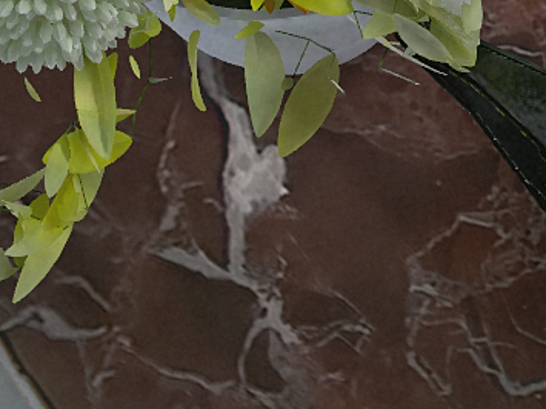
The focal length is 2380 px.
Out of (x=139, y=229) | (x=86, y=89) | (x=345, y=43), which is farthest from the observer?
(x=139, y=229)

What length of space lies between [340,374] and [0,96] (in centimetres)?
14.9

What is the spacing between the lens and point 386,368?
0.771 meters

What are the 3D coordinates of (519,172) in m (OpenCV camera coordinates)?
(0.075, -0.010, 0.722)

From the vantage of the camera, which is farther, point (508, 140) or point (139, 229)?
point (139, 229)

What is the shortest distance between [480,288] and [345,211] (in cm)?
5.1

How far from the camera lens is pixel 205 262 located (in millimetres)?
783

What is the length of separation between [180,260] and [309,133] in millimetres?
98

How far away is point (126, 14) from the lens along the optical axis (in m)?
0.657

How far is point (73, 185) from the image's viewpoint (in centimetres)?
69.0

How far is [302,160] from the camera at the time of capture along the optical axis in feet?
2.591

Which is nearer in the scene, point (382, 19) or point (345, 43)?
point (382, 19)

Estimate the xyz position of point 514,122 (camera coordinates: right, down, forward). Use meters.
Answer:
(0.069, -0.024, 0.682)

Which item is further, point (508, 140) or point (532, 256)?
point (532, 256)

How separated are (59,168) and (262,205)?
0.129m

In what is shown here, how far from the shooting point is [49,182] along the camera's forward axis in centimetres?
67.0

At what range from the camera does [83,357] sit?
30.59 inches

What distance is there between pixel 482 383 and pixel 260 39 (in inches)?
5.72

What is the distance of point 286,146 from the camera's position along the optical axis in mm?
705

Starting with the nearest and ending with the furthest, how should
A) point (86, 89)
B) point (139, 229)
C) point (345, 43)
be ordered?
1. point (86, 89)
2. point (345, 43)
3. point (139, 229)

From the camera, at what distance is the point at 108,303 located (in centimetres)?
78.1

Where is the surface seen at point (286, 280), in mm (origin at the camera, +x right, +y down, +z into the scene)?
(5, 25, 780)

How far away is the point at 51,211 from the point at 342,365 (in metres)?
0.133
